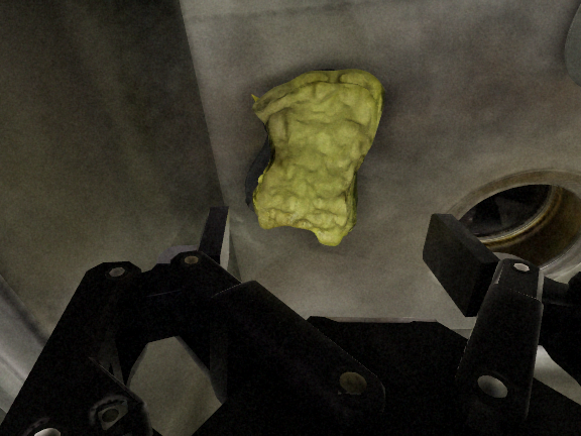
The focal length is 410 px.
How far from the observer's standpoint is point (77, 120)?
16.0cm

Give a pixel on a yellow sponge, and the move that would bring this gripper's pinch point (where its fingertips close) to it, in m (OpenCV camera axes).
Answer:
(337, 139), offset (0.009, -0.040, 0.035)

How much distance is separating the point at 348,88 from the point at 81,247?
0.133 metres

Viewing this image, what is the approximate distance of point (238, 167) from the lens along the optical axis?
239mm

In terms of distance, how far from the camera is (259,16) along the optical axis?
0.608 feet

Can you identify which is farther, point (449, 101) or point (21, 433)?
point (449, 101)

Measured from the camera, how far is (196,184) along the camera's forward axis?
9.55 inches

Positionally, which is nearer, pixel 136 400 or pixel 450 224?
pixel 136 400

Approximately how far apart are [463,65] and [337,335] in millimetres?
168

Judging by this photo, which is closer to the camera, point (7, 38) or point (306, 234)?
point (7, 38)

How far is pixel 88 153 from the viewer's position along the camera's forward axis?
0.167m

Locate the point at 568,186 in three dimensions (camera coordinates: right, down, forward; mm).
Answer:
(174, -20, 263)

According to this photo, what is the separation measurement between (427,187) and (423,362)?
0.613 feet

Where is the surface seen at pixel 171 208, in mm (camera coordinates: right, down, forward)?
(-72, -6, 242)

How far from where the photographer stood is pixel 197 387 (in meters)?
0.307

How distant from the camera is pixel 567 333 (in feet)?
0.384

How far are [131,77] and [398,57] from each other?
0.423 feet

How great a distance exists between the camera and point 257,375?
81 millimetres
